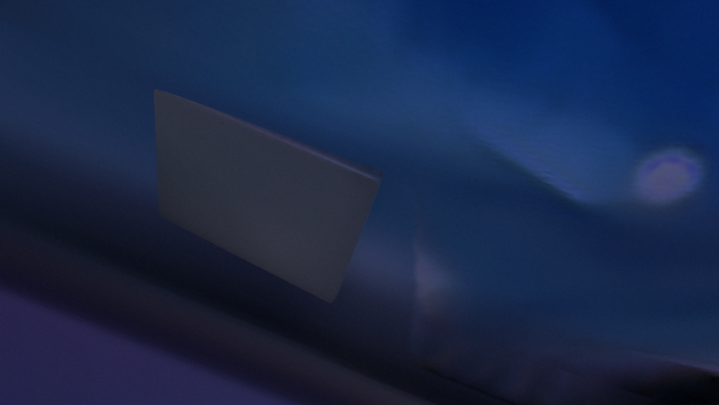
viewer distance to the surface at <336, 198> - 168 mm
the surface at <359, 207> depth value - 167 mm
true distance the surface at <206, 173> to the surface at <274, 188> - 28 mm
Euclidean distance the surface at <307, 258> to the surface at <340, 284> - 17 mm
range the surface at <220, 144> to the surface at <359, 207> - 53 mm
